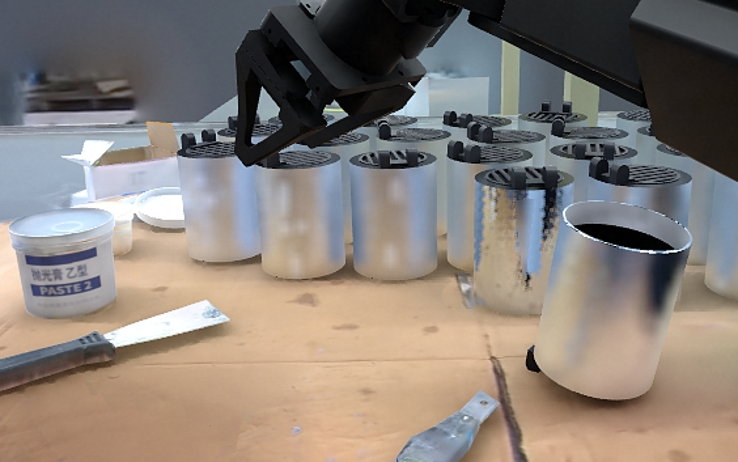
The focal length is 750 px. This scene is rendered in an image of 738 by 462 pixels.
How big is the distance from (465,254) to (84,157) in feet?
2.20

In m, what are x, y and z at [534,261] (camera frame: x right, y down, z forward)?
(0.136, 0.025, 0.612)

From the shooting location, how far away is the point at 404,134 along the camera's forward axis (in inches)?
32.81

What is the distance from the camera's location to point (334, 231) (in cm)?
72.7

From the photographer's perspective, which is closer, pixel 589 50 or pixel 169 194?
pixel 589 50

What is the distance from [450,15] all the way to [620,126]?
51.1 centimetres

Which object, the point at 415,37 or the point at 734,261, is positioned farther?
the point at 734,261

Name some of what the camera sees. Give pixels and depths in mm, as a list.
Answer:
- putty knife (105, 346): 576 mm
- silver cylinder (288, 244): 714 mm
- white paste tub (85, 284): 654 mm

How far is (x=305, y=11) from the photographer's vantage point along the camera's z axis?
0.44 m

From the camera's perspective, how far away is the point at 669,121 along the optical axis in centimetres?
27.8

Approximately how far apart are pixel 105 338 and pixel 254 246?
0.22 metres

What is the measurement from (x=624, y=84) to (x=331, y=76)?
0.580 ft

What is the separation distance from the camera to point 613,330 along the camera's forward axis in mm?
471

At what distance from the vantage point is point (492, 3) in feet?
1.22

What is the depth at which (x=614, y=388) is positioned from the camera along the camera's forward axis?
487 millimetres

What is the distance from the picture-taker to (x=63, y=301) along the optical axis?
0.65 meters

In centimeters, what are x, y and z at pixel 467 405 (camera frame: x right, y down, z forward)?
(6.4, 11.3, 48.7)

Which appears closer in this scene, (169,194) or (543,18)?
(543,18)
